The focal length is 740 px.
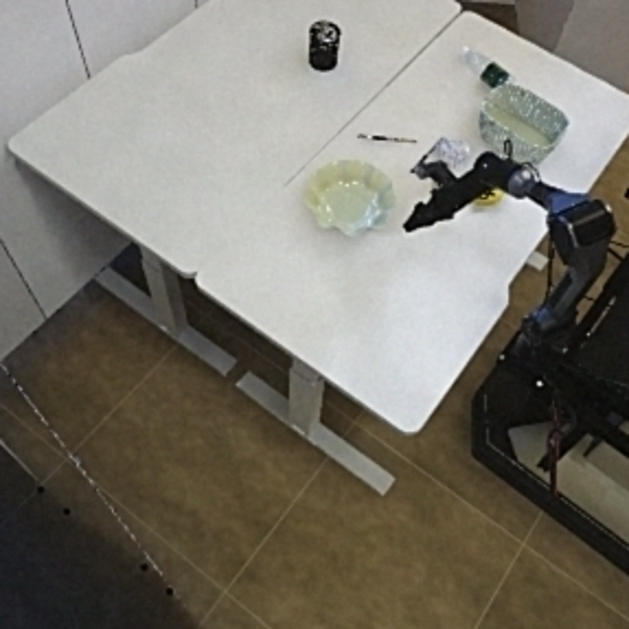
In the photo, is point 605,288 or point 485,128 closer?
point 605,288

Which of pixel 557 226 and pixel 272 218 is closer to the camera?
pixel 557 226

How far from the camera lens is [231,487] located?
7.223ft

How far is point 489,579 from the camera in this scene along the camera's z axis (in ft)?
6.907

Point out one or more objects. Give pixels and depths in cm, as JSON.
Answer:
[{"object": "pale blue-green basket", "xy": [507, 121], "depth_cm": 192.4}, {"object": "light green wavy bowl", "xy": [360, 198], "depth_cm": 178.3}, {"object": "black mesh pen holder", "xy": [323, 53], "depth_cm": 201.0}]

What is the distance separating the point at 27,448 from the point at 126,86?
3.539ft

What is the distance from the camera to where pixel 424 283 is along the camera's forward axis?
1.681 metres

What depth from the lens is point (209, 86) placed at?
6.344 ft

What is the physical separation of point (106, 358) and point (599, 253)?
163.0 cm

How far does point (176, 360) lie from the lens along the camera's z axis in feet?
7.814

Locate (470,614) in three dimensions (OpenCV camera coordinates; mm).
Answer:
(427, 817, 2061)

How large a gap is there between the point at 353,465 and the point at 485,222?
2.802 ft

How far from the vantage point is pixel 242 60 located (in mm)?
1985

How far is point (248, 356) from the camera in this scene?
2398 mm

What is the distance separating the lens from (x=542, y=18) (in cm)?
284.7

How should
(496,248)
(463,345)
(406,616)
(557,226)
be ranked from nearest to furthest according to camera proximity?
(557,226)
(463,345)
(496,248)
(406,616)

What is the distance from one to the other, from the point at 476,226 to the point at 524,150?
0.783ft

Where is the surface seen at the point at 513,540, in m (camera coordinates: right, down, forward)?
(0.577, 0.649, 2.157)
